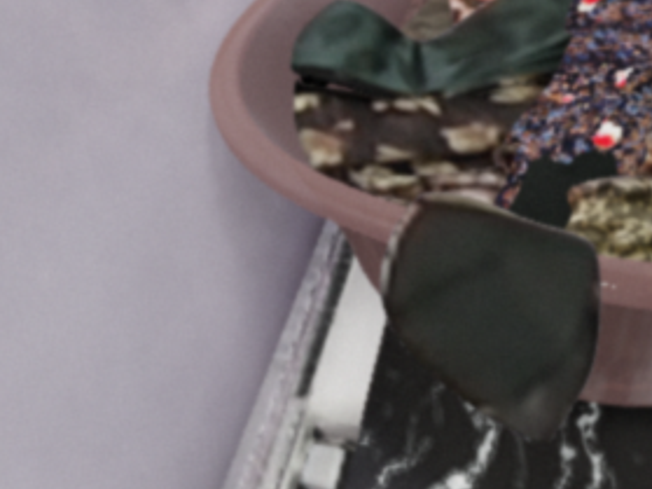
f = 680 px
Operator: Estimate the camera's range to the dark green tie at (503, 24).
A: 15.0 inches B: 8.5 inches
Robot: A
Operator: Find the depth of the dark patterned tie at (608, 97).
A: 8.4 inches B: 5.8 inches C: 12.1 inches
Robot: C
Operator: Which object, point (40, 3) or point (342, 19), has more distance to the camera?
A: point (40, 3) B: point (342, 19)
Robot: B
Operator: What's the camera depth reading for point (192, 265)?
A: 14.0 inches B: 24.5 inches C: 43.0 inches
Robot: A
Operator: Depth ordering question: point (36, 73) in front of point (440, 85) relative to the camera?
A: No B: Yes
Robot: B
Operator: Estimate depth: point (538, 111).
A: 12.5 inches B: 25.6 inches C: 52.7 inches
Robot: A
